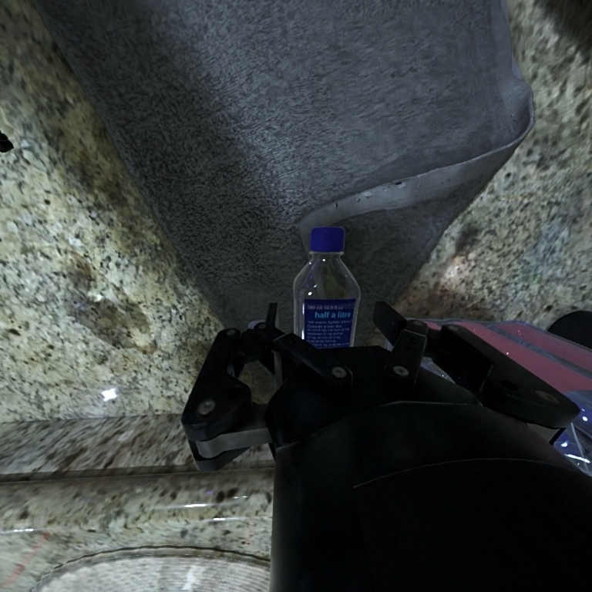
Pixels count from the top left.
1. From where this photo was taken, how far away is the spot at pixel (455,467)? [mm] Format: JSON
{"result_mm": 27}
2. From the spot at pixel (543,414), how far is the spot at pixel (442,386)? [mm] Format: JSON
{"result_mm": 30}
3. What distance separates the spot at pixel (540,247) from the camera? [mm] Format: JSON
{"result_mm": 213}
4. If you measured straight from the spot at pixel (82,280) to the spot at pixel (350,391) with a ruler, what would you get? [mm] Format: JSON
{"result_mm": 310}
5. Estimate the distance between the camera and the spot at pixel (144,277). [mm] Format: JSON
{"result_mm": 211}
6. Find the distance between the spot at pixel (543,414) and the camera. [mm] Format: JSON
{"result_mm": 64}
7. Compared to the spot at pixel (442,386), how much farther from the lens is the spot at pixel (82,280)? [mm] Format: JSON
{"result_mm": 137}
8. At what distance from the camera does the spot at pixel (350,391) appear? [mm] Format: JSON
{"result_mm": 71}
